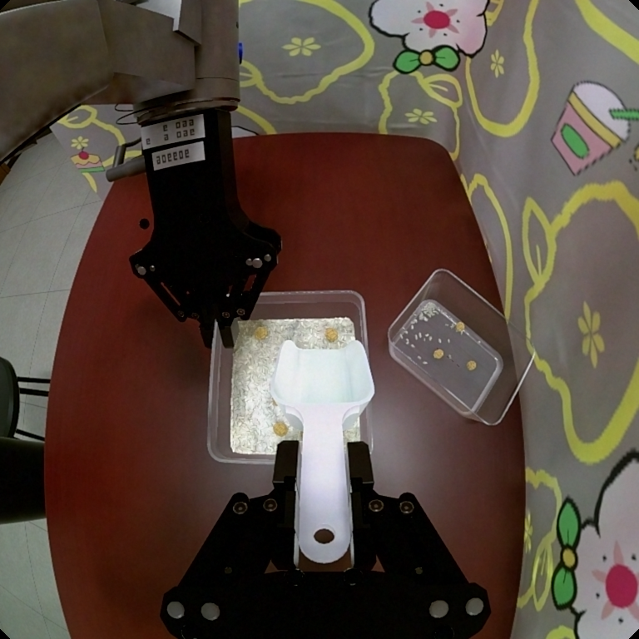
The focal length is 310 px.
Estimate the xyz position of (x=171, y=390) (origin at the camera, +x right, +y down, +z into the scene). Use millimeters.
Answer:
(-161, 78, 302)

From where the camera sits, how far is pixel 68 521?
9.17 inches

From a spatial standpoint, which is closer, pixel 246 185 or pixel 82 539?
pixel 82 539

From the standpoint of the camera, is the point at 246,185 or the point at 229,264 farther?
the point at 246,185

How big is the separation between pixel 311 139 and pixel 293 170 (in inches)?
3.40

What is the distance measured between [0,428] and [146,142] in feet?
3.358

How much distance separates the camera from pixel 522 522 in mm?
241

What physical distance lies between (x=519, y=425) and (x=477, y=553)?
0.503 feet

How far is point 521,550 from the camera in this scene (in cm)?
22.7

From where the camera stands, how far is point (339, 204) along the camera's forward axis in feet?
1.290

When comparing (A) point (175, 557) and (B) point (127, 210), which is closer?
(A) point (175, 557)

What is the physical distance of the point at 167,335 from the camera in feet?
1.067

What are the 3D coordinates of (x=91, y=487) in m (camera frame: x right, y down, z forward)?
(-0.271, 0.200, 0.254)

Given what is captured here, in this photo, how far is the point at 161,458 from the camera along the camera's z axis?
0.274 metres

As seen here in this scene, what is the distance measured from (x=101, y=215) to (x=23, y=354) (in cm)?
139.3

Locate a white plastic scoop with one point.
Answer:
[313, 398]

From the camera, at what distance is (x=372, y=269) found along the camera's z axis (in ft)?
1.165

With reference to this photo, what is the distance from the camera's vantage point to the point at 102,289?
1.146 ft

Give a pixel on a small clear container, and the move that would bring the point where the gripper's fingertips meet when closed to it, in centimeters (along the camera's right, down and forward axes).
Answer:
(427,309), offset (12.0, -6.3, 21.6)
